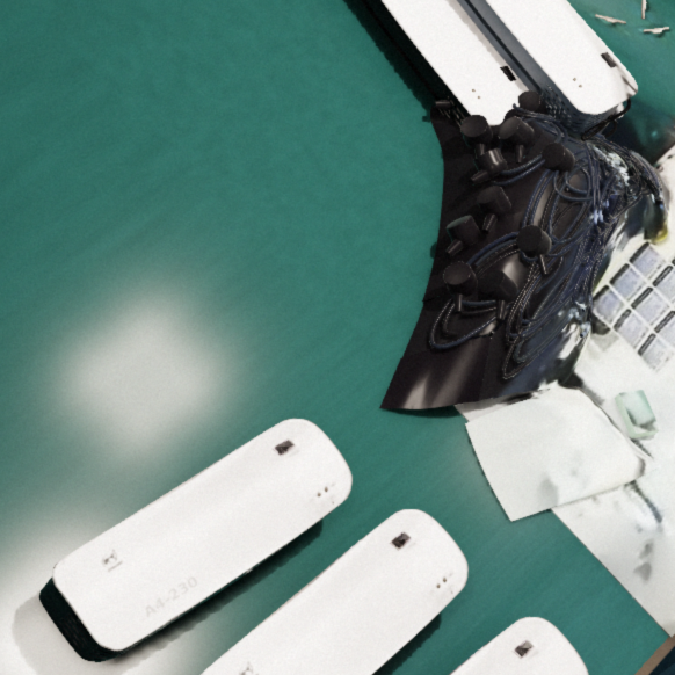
**Question:** Distance of the white sheet near (x=572, y=441) from the lens? (Unit: m) Digits only.
**Answer:** 2.73

**Question:** The white sheet near (x=572, y=441) is how far from the spot at pixel (x=483, y=173)? (Unit: m) Digits only.
**Answer:** 0.35

**Question:** Checking: how far is the spot at pixel (x=521, y=56) from my camera right now? (Unit: m) Digits only.
**Answer:** 2.90

**Question:** How far are the spot at pixel (x=521, y=56) and the spot at pixel (x=249, y=62) from each other? (Unit: m) Digits only.
**Answer:** 0.35

**Question:** How far away does the spot at pixel (x=630, y=306) sit from the point where this was shot? (Unit: m) Digits only.
**Answer:** 2.91

**Question:** What's the z-distance of the spot at pixel (x=196, y=94) from the camera? (Unit: m) Digits only.
**Answer:** 2.79

